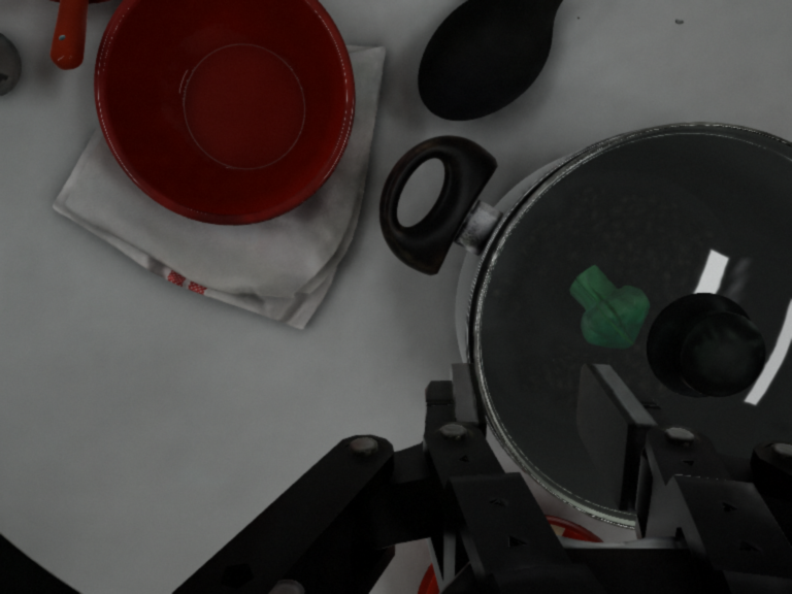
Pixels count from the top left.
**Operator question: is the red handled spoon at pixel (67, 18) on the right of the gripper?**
Nope.

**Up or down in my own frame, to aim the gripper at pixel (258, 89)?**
In the end effector's frame, the vertical direction toward pixel (258, 89) is up.

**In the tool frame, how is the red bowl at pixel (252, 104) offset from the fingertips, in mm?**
Using the gripper's own axes, the move from the fingertips to the red bowl at pixel (252, 104) is 148 millimetres to the left, 85 millimetres up and 289 millimetres forward.

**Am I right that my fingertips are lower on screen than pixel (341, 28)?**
Yep.

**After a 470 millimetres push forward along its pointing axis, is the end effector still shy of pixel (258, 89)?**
Nope.

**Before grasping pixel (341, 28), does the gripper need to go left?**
Yep.

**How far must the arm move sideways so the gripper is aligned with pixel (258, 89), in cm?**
The horizontal offset in the image from the tool tip to pixel (258, 89) is 14.3 centimetres to the left.

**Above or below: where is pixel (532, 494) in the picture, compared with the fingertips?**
In the picture, pixel (532, 494) is below the fingertips.

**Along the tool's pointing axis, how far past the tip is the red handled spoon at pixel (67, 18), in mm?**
The approach-axis offset between the TCP and the red handled spoon at pixel (67, 18) is 225 millimetres.

